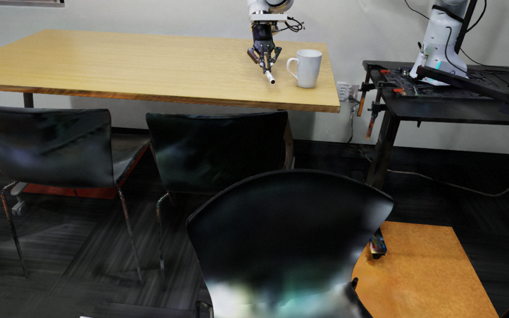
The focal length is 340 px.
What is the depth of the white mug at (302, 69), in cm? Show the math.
True size ≈ 14.3 cm
Edge pixels: (299, 87), (306, 49)
Size in pixels = √((306 − 299)² + (87 − 49)²) = 39 px
Distance = focal length × true size / size in pixels = 340 × 14.3 / 39 = 124.7 cm
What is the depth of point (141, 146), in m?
1.478
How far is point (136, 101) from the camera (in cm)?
226.0
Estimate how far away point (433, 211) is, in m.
1.896
